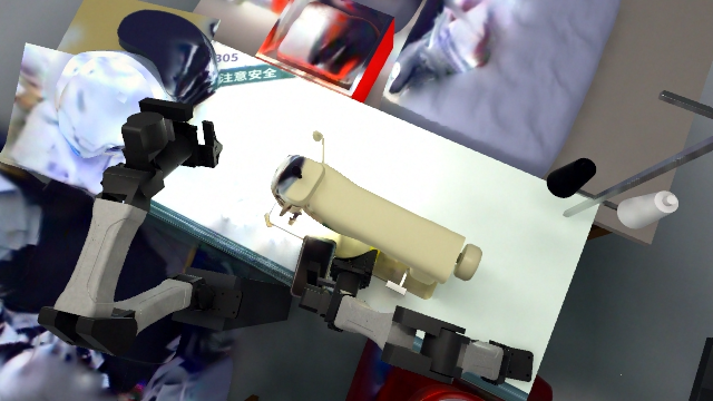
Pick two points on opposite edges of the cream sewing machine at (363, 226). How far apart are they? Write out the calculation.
Actual span ≈ 43.8 cm
Edge pixels: (278, 165), (442, 283)
Span in the image = √((442 − 278)² + (283 − 165)²) = 202 px
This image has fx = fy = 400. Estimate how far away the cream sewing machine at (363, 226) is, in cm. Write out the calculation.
Distance = focal length × actual span ÷ span in the image = 400 × 43.8 ÷ 202 = 86.7 cm
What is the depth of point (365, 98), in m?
1.34
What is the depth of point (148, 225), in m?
1.29
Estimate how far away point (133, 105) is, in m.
1.13
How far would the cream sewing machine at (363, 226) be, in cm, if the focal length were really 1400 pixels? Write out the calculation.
Distance = focal length × actual span ÷ span in the image = 1400 × 43.8 ÷ 202 = 303.6 cm
